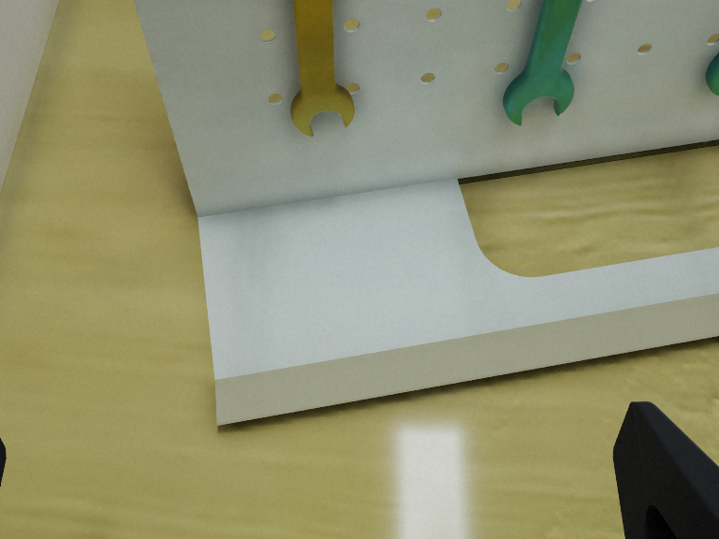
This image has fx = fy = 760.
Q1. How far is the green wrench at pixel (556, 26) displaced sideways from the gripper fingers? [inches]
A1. Right: 2.8 inches

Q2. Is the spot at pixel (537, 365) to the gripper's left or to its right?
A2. Right

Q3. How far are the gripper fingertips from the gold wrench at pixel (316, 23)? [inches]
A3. 5.5 inches

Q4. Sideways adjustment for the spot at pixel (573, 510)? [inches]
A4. Right: 3.0 inches

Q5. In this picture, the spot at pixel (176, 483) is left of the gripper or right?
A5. Left

